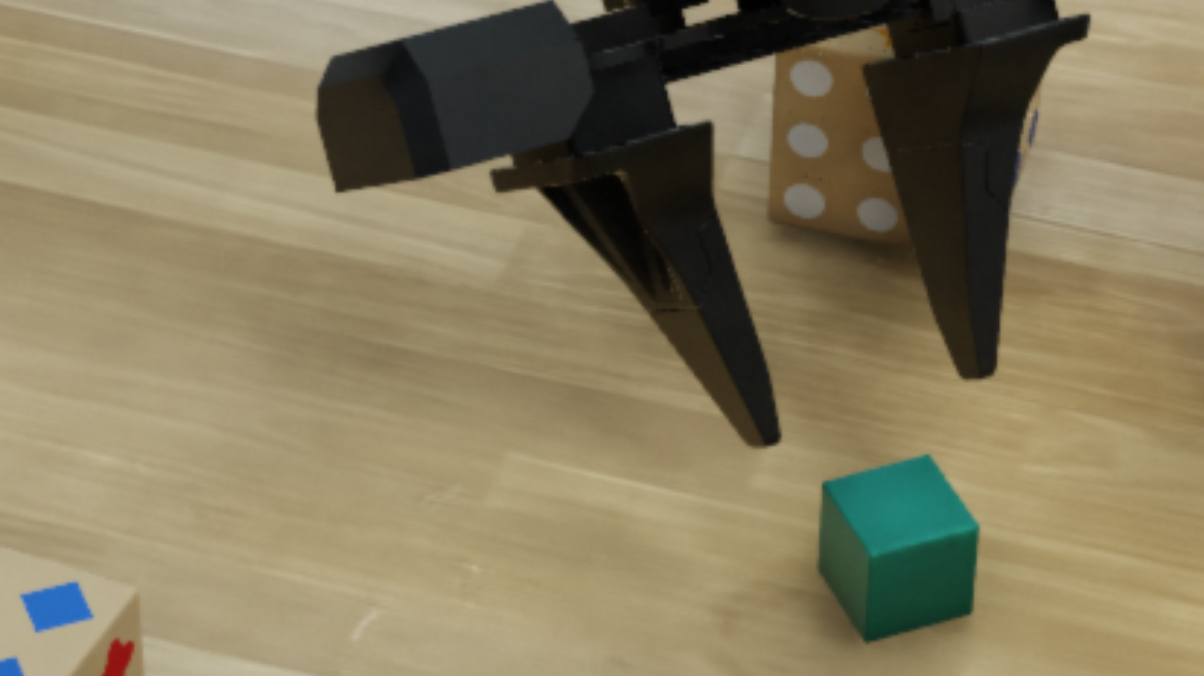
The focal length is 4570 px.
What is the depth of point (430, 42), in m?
0.898
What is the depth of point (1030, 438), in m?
1.018
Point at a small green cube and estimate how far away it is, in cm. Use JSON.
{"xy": [911, 537], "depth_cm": 95.1}
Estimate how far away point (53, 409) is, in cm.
101.2
